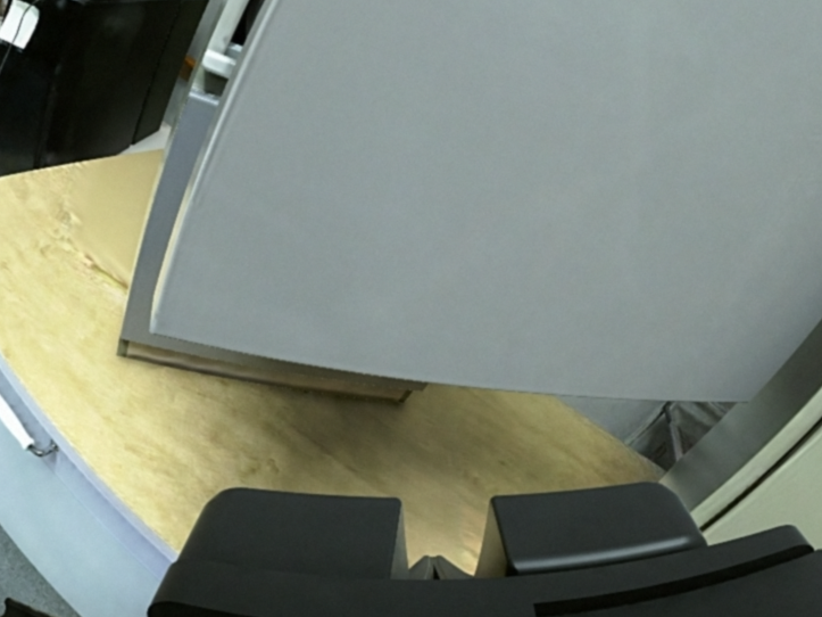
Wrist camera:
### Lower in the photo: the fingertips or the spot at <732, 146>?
The fingertips

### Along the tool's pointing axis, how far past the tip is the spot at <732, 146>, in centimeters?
3.6 centimeters

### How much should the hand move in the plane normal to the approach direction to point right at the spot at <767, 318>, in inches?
Right 7.2 inches, up 1.3 inches

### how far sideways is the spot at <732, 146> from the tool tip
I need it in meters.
Right 0.096 meters

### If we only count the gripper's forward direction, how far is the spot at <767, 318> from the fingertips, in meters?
0.106 meters

